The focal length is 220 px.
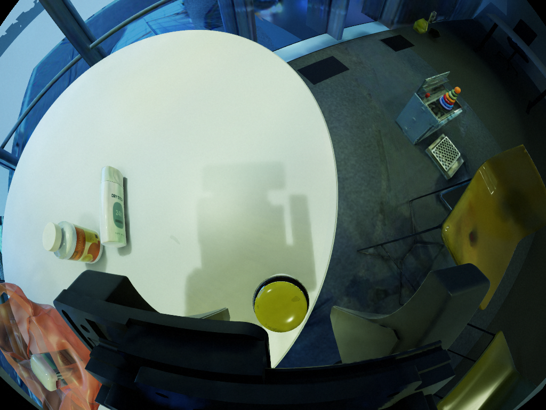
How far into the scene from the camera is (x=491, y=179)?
61.8cm

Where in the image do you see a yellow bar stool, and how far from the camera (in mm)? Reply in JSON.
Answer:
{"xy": [495, 229], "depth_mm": 602}

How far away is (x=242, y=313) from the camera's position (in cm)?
25.4

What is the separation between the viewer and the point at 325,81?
1646 mm

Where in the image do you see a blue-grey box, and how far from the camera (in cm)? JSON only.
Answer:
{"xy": [415, 115], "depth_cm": 130.4}

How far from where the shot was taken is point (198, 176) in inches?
12.15

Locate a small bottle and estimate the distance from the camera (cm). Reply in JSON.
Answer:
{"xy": [89, 249], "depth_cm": 25.0}

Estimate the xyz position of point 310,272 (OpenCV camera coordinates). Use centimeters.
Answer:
(4.6, 8.3, 26.5)

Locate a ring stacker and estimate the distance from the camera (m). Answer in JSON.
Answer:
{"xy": [446, 105], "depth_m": 1.106}

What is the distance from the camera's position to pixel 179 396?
0.081 ft

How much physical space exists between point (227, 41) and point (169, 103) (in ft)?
0.673

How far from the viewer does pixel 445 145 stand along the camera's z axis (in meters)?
1.408

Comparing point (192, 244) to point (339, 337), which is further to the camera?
point (192, 244)

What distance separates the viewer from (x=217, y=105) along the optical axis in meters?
0.346

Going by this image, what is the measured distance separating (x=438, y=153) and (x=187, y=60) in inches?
70.61

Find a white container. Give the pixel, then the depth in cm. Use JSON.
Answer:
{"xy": [110, 215], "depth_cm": 25.7}

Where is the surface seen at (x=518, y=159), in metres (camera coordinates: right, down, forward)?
(0.943, -0.173, 0.475)

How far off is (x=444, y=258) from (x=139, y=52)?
194.9cm

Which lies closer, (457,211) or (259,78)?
(259,78)

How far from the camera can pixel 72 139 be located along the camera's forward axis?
14.03 inches

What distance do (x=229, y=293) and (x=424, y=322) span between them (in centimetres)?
24.7

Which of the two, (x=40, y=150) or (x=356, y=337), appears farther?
(x=40, y=150)
